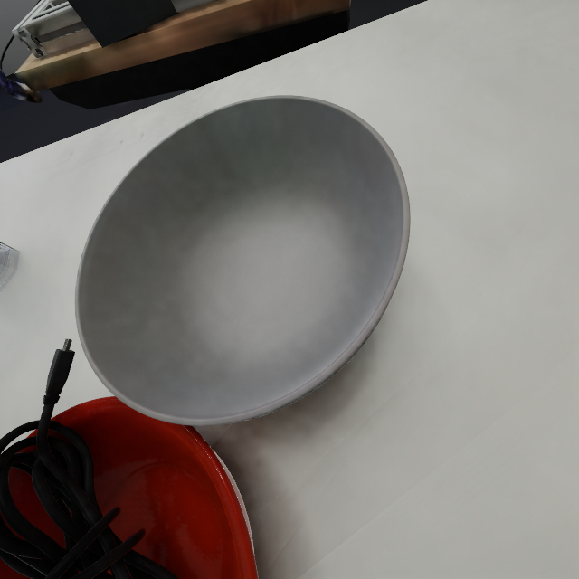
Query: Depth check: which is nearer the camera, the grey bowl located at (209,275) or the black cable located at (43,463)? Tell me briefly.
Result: The black cable.
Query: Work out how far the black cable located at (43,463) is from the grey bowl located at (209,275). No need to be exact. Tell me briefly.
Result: Best guess: 13 centimetres.
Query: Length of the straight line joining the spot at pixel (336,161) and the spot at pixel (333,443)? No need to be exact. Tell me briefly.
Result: Best guess: 16 centimetres.
